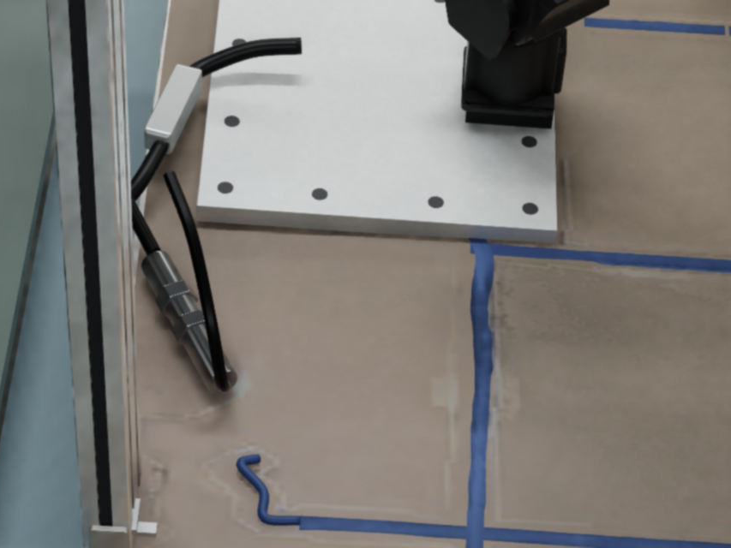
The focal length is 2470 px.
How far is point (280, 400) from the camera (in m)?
1.593
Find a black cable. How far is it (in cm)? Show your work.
Pixel: (170, 176)
Edge pixels: (172, 171), (227, 391)
Span in the image = √((227 - 172)² + (391 - 171)²) = 227 px
Physical span ≈ 14.4 cm
Distance = focal length × physical span / span in the image = 2470 × 14.4 / 227 = 156.7 cm
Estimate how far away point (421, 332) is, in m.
1.635
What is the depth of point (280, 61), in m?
1.782
